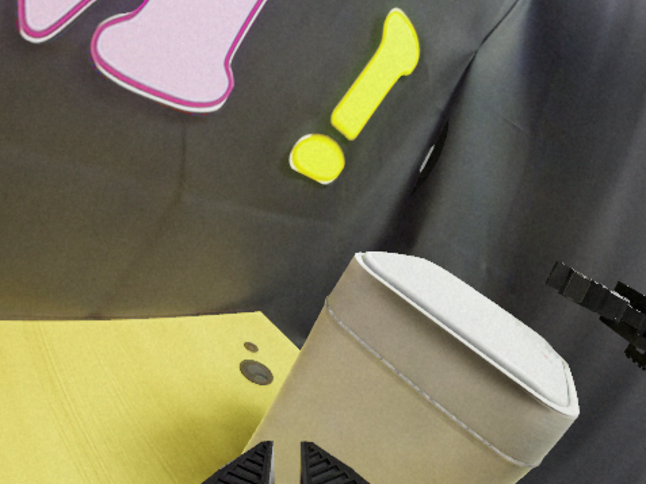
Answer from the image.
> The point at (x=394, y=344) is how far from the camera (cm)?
23.8 centimetres
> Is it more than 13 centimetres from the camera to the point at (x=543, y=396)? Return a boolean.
true
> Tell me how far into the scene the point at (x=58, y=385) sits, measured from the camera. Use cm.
32.5 centimetres
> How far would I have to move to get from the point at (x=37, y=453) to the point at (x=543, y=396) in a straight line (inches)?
16.5 inches
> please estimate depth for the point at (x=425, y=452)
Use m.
0.218 metres
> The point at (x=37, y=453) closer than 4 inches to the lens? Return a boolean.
false
